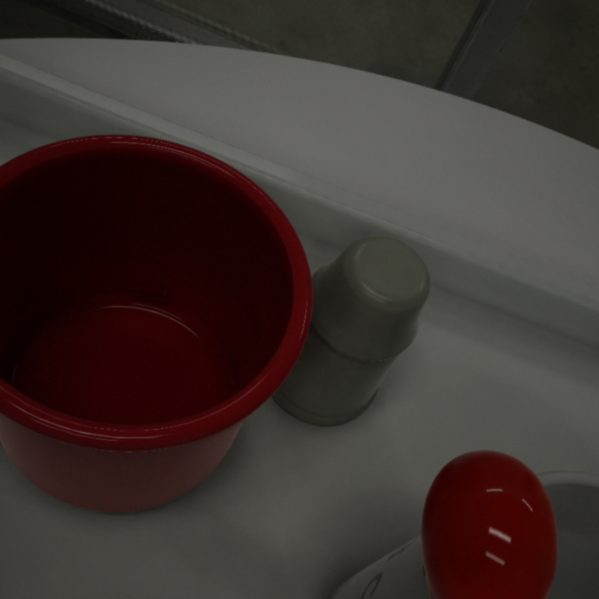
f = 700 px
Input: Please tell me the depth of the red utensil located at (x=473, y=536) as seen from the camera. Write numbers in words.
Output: six centimetres
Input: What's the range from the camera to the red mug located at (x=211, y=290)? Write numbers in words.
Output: twenty-four centimetres
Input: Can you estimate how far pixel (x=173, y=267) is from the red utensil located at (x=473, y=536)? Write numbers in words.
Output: nineteen centimetres
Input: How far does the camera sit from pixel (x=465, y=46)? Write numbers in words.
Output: one hundred twenty centimetres
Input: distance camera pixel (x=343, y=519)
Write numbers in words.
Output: twenty-four centimetres
